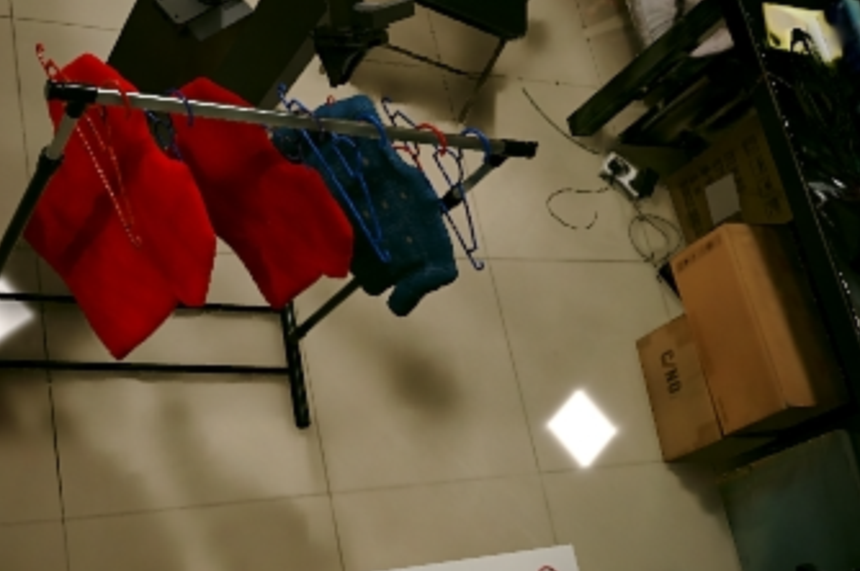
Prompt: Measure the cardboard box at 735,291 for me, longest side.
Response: 0.55 m

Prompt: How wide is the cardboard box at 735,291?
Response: 0.32 m

